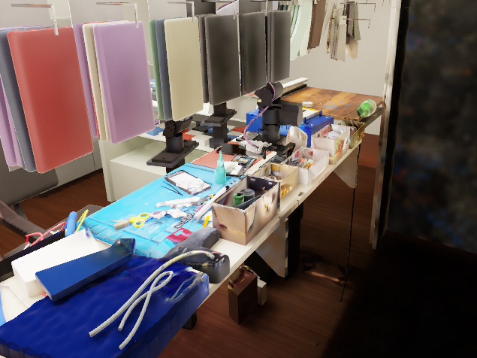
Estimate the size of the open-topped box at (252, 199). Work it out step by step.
True span ~ 20.5 cm
Endpoints: (219, 233), (273, 179)
Apparent span = sqrt((273 - 219)**2 + (233 - 179)**2) = 76 px
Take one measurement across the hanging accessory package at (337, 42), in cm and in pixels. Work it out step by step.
True span ~ 16.6 cm
Endpoints: (337, 60), (339, 15)
Apparent span = sqrt((339 - 337)**2 + (60 - 15)**2) = 45 px
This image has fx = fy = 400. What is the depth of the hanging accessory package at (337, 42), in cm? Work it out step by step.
Depth = focal length * true span / apparent span = 400 * 16.6 / 45 = 147.6 cm
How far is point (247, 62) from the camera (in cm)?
82.3
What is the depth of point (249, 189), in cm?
107.1
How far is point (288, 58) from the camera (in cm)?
97.5
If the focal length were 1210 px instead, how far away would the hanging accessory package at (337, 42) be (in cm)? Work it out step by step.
Depth = focal length * true span / apparent span = 1210 * 16.6 / 45 = 446.4 cm
